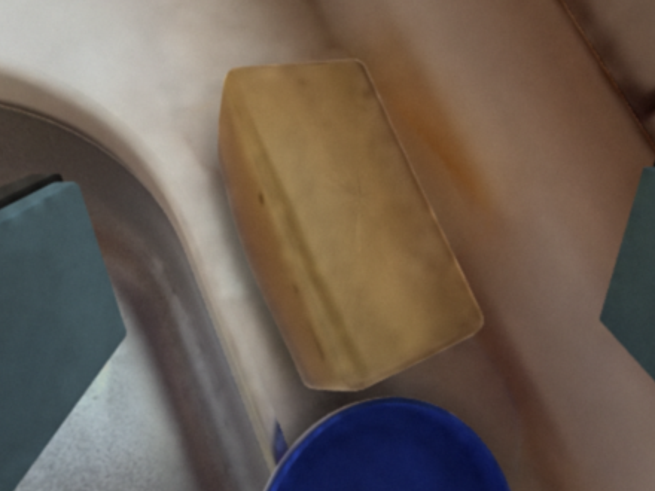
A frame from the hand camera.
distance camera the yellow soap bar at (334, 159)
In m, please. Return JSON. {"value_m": 0.117}
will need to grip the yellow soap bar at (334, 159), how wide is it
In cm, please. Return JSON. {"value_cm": 5.9}
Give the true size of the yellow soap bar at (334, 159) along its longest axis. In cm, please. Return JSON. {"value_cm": 9.1}
